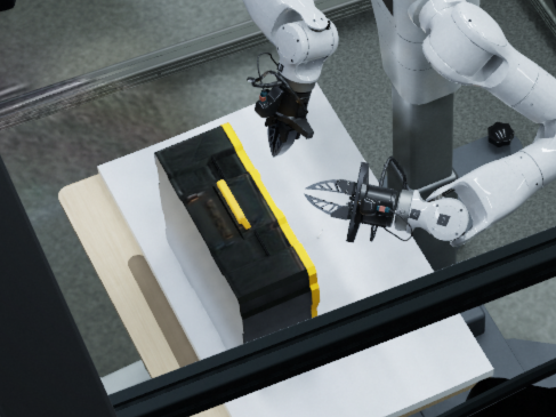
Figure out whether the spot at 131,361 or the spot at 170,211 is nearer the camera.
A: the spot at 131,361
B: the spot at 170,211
B: the spot at 170,211
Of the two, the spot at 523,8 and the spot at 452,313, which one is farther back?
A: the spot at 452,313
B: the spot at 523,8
B: the spot at 523,8
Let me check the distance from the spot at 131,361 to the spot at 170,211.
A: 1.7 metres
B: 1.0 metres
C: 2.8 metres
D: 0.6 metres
B: 1.0 metres
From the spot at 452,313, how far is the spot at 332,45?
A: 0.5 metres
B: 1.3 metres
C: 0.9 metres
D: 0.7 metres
B: 1.3 metres
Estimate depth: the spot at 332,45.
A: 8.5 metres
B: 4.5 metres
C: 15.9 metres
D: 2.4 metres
B: 4.5 metres
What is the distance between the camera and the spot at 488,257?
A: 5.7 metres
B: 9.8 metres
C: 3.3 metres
C: 3.3 metres
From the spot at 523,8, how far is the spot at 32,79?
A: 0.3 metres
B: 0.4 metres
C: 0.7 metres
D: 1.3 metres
D: 1.3 metres
